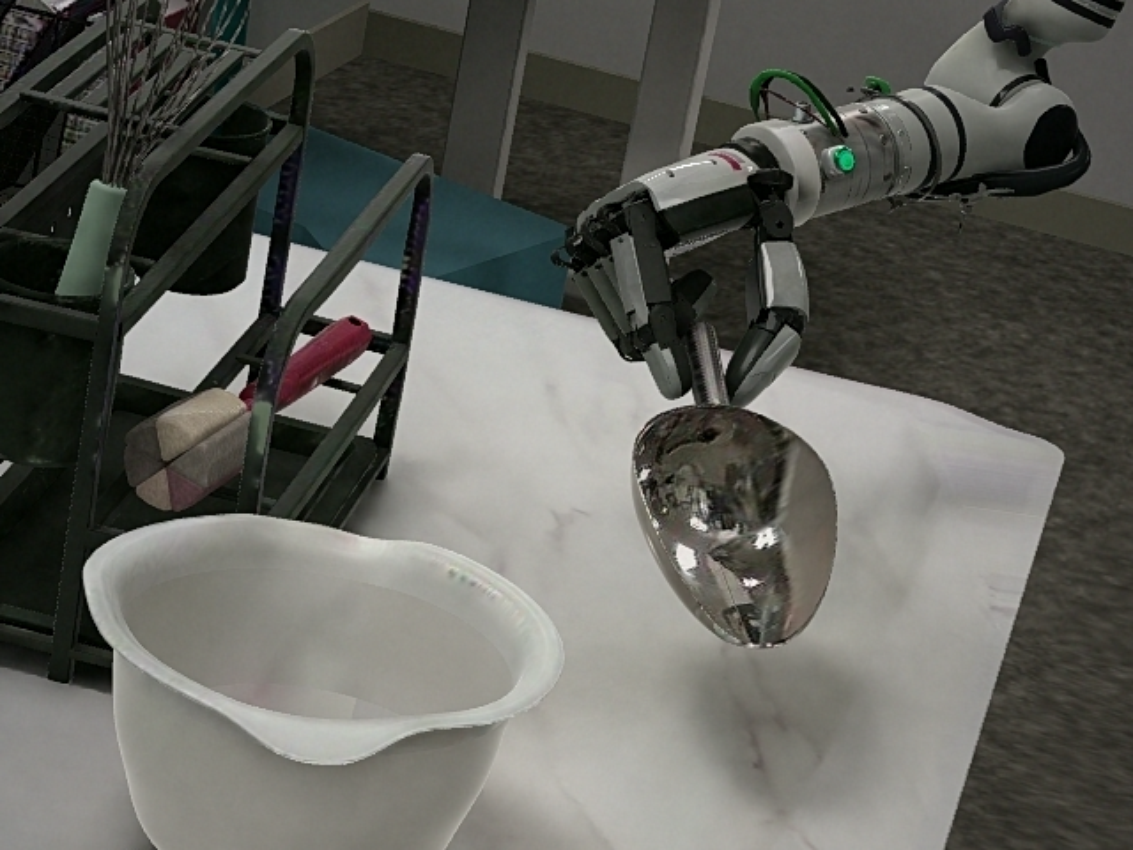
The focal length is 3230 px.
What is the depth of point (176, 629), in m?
1.471
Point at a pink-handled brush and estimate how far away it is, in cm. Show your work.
Position in the image: (184, 434)
Edges: (175, 402), (224, 483)
Size in pixels = √((224 − 175)² + (483 − 402)²) = 95 px
True size ≈ 4.8 cm
Distance from the camera = focal length × true size ÷ size in pixels = 3230 × 4.8 ÷ 95 = 163.2 cm
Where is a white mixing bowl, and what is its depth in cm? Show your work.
Position in the image: (399, 647)
Edges: (113, 681), (557, 681)
Size in pixels = 557 − 113 = 444 px
True size ≈ 19.0 cm
Distance from the camera = focal length × true size ÷ size in pixels = 3230 × 19.0 ÷ 444 = 138.2 cm
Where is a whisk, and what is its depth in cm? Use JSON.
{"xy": [84, 245], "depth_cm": 156.4}
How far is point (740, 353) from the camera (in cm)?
172.9
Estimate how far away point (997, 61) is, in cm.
190.9
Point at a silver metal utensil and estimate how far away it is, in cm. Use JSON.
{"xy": [742, 549], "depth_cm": 166.6}
